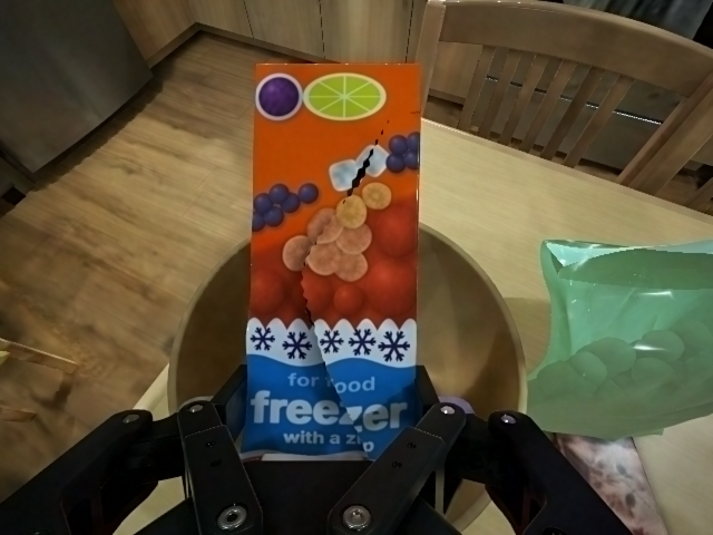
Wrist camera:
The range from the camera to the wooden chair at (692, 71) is 491 millimeters.
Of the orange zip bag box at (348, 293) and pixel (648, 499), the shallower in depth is the orange zip bag box at (348, 293).
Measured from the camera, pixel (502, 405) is 258 millimeters away.
